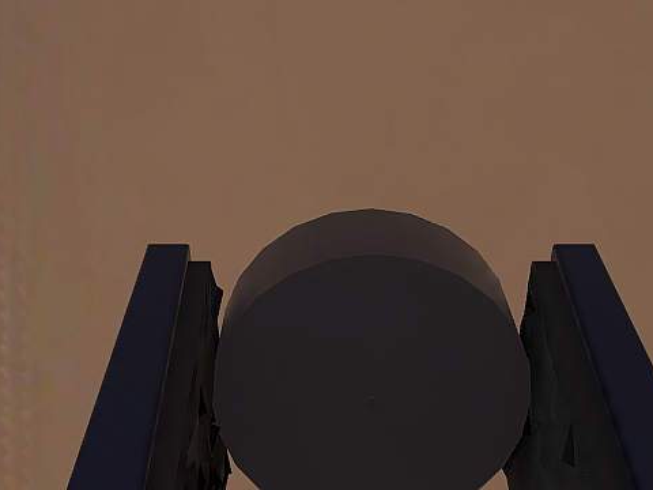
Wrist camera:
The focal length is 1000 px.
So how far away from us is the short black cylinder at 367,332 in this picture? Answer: approximately 84 millimeters
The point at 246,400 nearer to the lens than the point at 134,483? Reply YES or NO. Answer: NO
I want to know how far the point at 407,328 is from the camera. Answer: approximately 84 millimeters
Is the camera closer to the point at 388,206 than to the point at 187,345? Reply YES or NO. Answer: NO
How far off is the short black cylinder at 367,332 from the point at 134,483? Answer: approximately 26 millimeters
